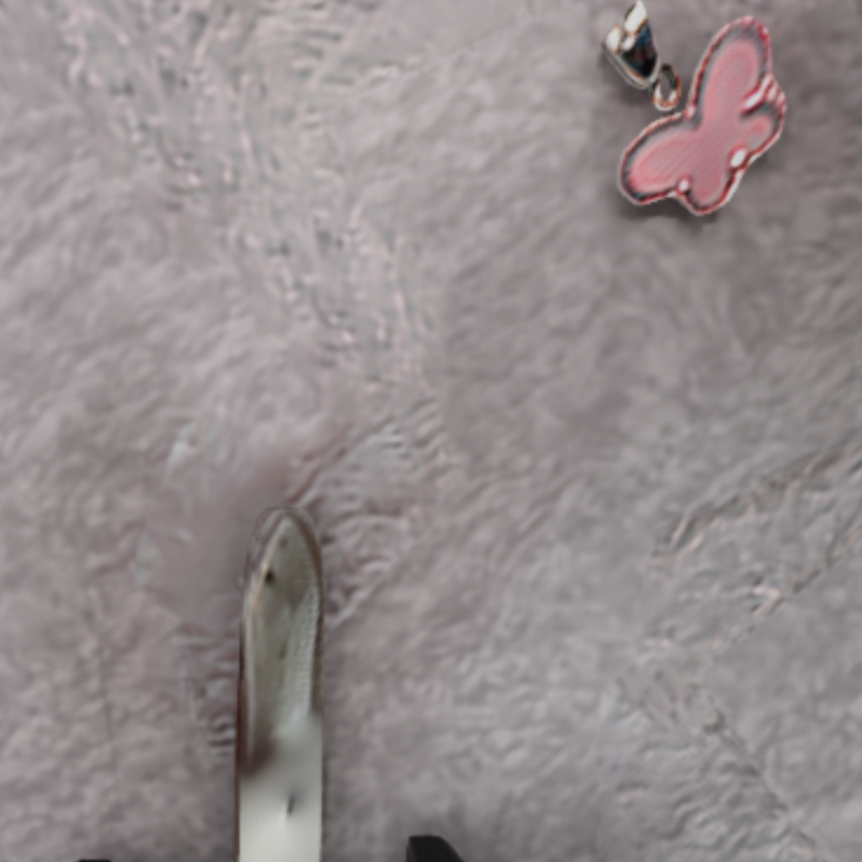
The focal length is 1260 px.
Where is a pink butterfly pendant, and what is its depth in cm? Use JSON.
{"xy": [689, 144], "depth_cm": 10.0}
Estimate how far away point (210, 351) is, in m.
0.10
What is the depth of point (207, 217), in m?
0.10
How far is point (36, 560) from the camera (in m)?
0.11
